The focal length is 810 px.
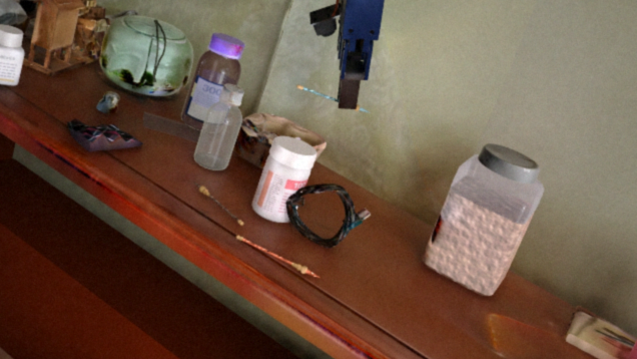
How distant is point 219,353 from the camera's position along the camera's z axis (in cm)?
120.1

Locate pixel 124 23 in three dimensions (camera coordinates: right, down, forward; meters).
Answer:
(-0.283, -0.227, 1.181)

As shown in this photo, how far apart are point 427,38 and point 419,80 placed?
59 millimetres

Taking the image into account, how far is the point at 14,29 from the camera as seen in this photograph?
1046mm

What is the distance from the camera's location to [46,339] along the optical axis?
1303 mm

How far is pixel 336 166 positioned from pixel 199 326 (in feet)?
1.061

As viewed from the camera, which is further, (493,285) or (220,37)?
(220,37)

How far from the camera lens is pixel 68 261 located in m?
1.288

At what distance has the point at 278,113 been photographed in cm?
125.0

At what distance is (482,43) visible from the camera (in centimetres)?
108.0

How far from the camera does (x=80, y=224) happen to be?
4.609 ft

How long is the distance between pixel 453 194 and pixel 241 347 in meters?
0.464

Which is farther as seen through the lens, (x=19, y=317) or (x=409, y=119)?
(x=19, y=317)

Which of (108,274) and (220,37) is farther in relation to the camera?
(108,274)

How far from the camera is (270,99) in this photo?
1.252m

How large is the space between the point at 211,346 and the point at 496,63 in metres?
0.580

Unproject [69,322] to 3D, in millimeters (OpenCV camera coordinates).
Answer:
(-390, 224, 1268)
